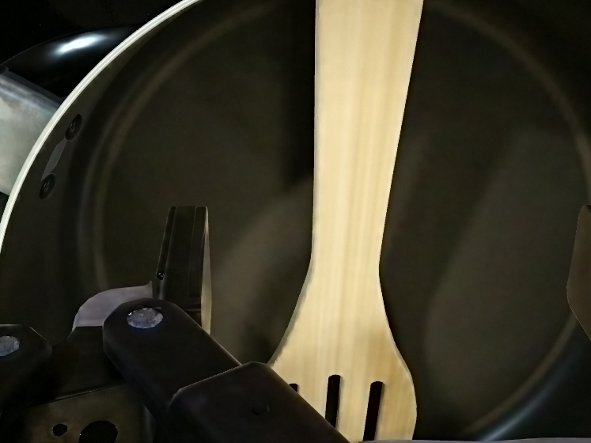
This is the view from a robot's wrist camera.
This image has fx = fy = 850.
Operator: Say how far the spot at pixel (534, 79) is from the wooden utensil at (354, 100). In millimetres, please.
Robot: The spot at pixel (534, 79) and the wooden utensil at (354, 100) sit about 107 millimetres from each other.
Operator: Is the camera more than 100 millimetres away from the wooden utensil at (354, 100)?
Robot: Yep.
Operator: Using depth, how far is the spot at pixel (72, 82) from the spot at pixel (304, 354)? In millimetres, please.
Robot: In the real scene, the spot at pixel (72, 82) and the spot at pixel (304, 354) are separated by 130 millimetres, point to point.
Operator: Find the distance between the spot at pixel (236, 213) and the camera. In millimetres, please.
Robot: The camera sees the spot at pixel (236, 213) at a depth of 301 millimetres.
